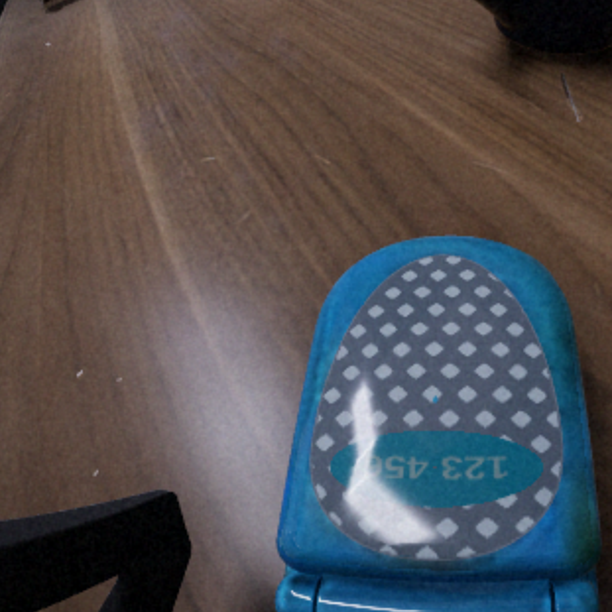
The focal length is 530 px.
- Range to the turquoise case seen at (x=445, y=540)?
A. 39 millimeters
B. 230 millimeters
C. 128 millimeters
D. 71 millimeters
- D.
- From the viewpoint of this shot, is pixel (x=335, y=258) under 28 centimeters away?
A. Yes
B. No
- A.
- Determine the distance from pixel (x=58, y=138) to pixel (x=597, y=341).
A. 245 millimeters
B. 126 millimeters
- A.
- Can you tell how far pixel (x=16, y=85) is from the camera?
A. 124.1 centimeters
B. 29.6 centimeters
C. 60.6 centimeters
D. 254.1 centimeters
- B.
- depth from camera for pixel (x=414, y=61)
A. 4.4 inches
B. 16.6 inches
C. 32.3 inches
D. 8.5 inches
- D.
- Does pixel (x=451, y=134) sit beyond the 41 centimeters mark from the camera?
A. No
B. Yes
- A.
